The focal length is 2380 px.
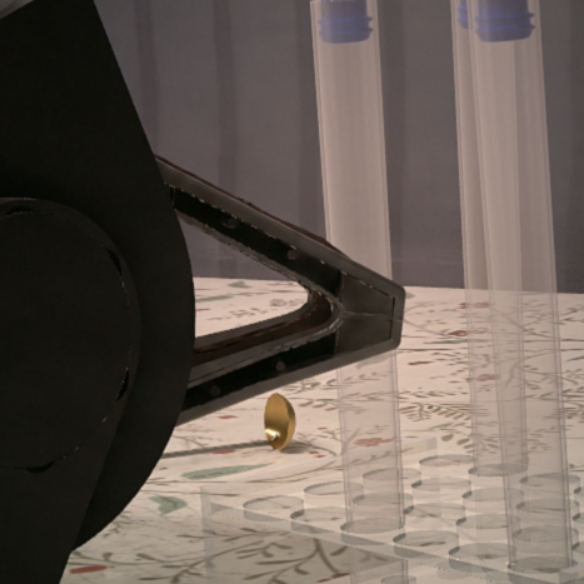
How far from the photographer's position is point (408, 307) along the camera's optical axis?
3.646ft

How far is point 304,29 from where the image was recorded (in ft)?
4.12

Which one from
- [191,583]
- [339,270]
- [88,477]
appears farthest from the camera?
[191,583]

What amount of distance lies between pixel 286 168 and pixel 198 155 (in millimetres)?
63

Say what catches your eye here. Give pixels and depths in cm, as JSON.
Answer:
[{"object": "gold utensil", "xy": [285, 429], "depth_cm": 81.7}, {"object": "clear test tube", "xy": [355, 213], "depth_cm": 53.7}]

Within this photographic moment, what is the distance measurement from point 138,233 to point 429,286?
35.85 inches

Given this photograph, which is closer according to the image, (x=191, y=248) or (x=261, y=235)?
(x=261, y=235)

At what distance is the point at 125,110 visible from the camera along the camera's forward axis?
1.017ft

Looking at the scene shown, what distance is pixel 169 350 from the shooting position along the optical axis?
1.042ft

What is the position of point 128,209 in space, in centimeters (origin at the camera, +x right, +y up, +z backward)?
(-2.1, 1.1, -31.1)

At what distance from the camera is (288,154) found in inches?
50.01

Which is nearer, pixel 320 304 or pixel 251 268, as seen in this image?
pixel 320 304

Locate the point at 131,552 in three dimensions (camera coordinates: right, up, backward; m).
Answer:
(-0.046, -0.075, -0.687)

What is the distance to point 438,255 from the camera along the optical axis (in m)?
1.21

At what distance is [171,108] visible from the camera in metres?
1.32

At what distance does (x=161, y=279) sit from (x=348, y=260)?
21.8cm

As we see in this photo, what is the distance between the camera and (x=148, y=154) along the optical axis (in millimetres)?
313

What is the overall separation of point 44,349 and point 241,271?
3.282 feet
